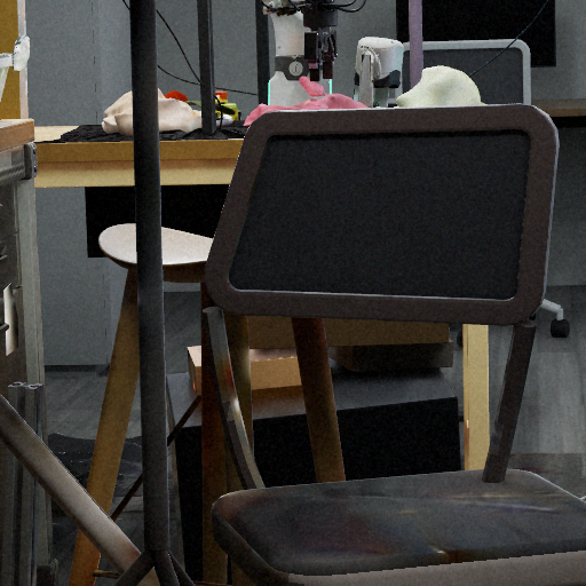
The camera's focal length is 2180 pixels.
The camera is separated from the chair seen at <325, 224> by 2.98 metres.
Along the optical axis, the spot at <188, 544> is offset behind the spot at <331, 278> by 0.63 metres.
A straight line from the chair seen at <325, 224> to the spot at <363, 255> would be 0.07 metres long.
